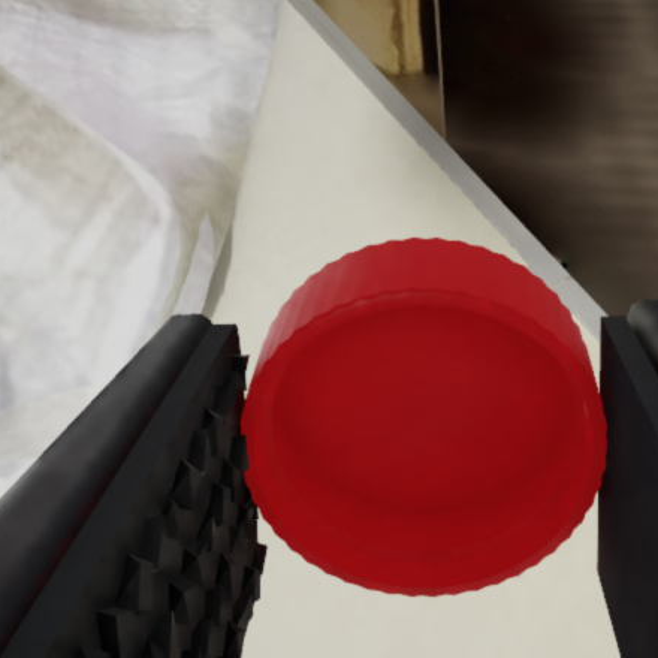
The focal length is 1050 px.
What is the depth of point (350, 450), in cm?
9.8
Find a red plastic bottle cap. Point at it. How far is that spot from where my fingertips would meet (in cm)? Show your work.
Where the fingertips would meet: at (425, 449), depth ≈ 9.2 cm
Red plastic bottle cap: at (388, 422), depth ≈ 9.7 cm
Forward = object depth - fingertip depth = 9.7 - 9.2 = 0.5 cm
Right of the fingertips ≈ -0.3 cm
Down from the fingertips ≈ -0.2 cm
Distance = √(forward² + right² + down²) = √(0.5² + (-0.3)² + (-0.2)²) = 0.6 cm
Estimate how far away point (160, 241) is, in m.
0.351
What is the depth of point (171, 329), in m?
0.084
